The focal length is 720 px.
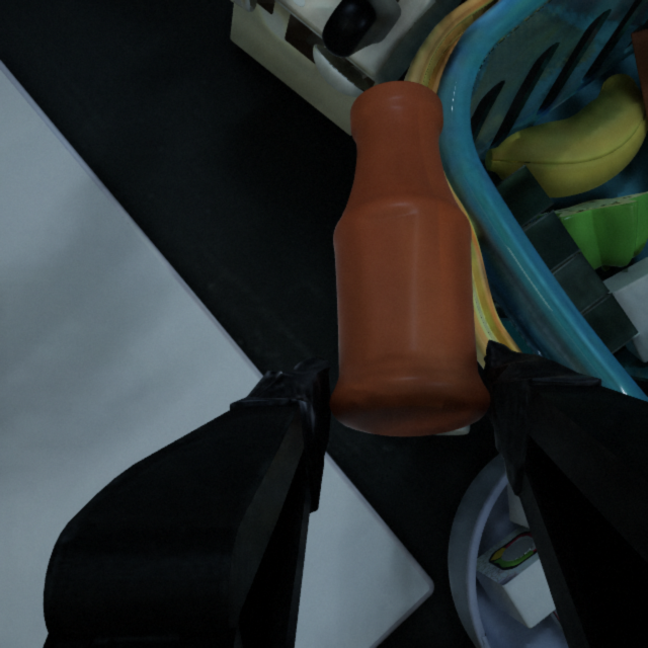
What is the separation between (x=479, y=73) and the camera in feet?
0.752

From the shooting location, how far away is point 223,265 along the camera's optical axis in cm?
33.0

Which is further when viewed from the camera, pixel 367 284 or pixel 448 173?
pixel 448 173

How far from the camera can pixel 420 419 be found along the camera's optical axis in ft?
0.448

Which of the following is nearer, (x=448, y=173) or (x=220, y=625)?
(x=220, y=625)

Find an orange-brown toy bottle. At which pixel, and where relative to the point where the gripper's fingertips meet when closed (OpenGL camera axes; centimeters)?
[417, 290], offset (0.1, 1.4, 1.5)

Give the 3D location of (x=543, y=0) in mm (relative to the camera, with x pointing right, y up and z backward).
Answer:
(69, 102, -226)

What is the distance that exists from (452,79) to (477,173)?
0.030 meters

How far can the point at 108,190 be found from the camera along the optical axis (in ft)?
1.051

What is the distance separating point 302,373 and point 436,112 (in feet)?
0.223

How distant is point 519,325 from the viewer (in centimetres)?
23.4

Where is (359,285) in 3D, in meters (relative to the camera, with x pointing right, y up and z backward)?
(0.007, 0.008, -0.139)

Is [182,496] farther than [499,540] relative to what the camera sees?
No

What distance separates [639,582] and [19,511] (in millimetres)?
262

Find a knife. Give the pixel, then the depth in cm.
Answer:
[354,25], 19.0 cm

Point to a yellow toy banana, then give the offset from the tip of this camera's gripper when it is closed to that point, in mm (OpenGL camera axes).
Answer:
(563,149), offset (92, 86, -175)

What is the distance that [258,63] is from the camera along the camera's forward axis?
0.343 meters

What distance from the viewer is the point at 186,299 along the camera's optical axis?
12.60 inches

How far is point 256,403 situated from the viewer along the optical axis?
118mm
